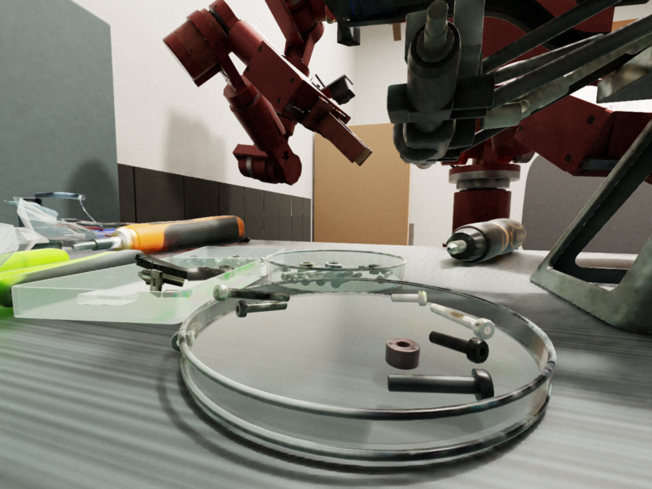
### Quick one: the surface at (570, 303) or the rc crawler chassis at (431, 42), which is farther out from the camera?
I'd go with the surface at (570, 303).

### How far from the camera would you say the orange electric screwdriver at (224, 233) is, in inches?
The depth is 13 inches.

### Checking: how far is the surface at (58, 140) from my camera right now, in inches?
16 inches.

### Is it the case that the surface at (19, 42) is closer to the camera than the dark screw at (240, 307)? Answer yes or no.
no

